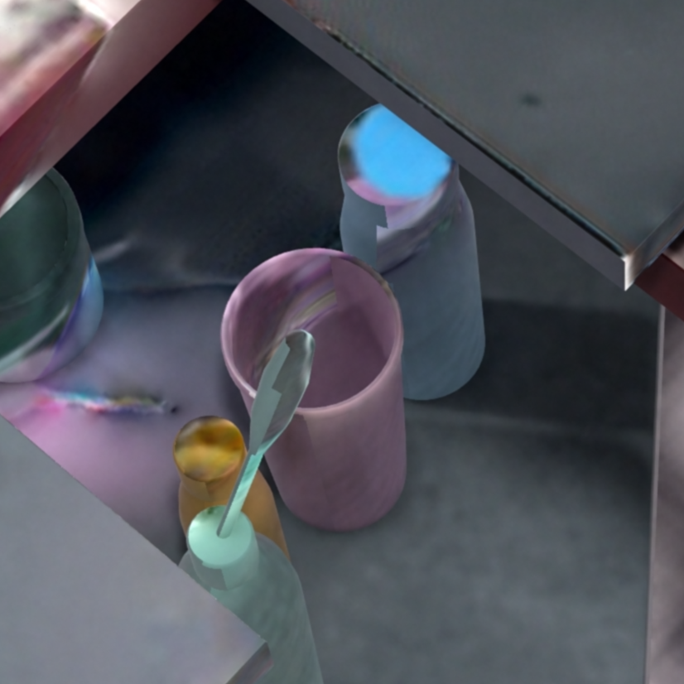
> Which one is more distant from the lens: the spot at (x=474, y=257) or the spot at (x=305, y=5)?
spot at (x=474, y=257)
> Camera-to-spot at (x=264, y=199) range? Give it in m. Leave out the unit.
1.64
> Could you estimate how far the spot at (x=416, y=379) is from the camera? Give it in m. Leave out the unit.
1.56
